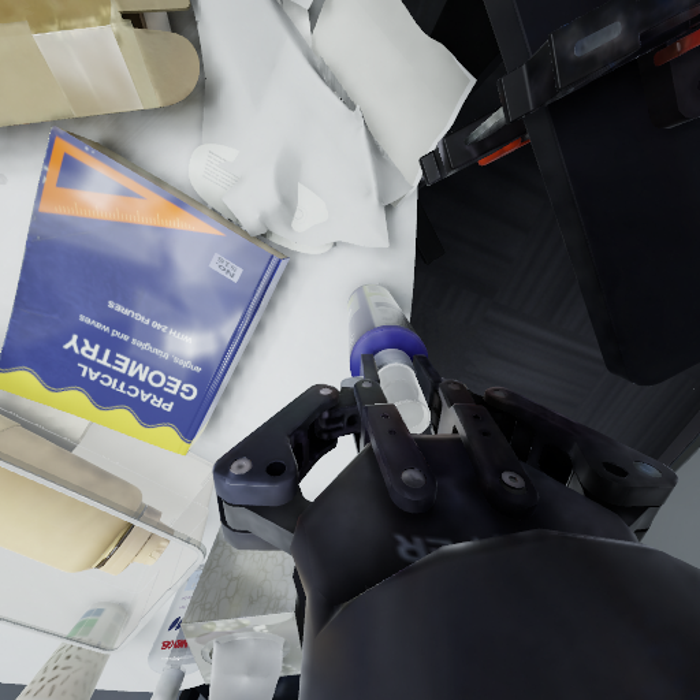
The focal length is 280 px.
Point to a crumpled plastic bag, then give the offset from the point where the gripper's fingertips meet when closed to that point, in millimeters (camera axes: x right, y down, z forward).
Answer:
(265, 88), offset (-93, -223, 56)

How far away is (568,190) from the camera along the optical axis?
0.15 meters

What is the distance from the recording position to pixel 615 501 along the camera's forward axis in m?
0.08

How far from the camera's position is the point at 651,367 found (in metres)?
0.19

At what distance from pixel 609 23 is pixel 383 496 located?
0.565ft

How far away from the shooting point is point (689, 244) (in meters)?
0.17

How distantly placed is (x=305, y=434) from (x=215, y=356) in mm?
208

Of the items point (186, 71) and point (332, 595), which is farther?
point (186, 71)

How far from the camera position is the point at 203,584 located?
0.998ft

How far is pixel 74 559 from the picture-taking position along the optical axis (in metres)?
0.28

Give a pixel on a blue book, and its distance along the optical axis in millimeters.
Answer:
[146, 287], 245 millimeters

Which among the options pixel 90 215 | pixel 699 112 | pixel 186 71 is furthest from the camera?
pixel 90 215

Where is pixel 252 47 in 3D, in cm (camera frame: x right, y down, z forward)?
(-7.3, -22.6, 20.9)

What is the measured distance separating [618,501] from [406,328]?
0.383ft

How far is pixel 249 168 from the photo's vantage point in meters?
0.25

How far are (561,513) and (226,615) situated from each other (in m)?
0.35

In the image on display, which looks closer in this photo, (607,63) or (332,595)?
(332,595)

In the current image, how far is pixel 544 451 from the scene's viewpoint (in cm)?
10.7

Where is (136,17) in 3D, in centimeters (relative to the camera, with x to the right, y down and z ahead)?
(-16.5, -25.7, 21.7)

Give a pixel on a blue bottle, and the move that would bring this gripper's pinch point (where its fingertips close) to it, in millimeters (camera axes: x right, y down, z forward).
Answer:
(368, 328), offset (-14, -25, 7)
